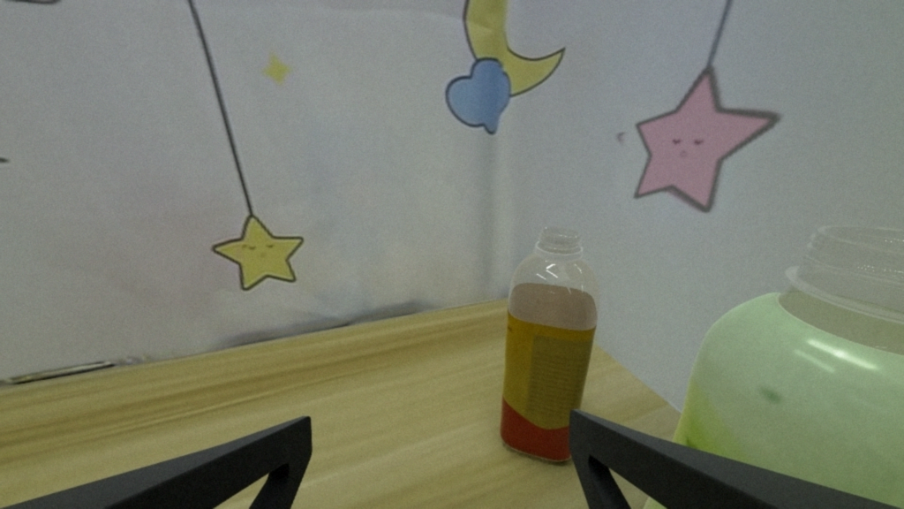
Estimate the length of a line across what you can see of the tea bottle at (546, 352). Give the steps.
Real span ~ 16.9 cm
Opposite edges: (532, 455), (564, 227)
Apparent span = sqrt((564 - 532)**2 + (455 - 227)**2) = 230 px
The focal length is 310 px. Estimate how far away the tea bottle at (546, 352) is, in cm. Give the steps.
Depth = focal length * real span / apparent span = 310 * 16.9 / 230 = 22.8 cm
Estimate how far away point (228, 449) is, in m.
0.07
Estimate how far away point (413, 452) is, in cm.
23.9
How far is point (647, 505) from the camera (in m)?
0.16
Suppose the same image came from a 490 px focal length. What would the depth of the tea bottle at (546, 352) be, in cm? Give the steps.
Depth = focal length * real span / apparent span = 490 * 16.9 / 230 = 36.0 cm
